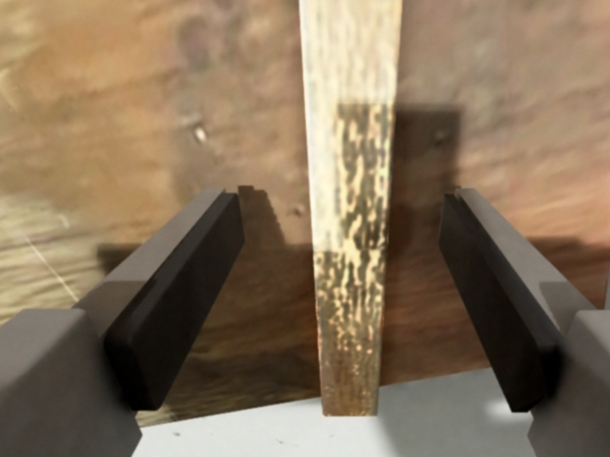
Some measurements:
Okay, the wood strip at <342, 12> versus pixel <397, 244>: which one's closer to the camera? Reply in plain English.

Looks like the wood strip at <342, 12>.

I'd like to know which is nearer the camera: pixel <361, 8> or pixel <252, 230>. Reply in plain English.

Pixel <361, 8> is closer to the camera.

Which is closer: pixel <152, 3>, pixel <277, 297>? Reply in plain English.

Closer: pixel <152, 3>

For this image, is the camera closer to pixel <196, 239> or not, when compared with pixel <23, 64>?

yes

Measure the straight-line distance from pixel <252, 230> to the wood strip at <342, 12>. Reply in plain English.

5.8 cm

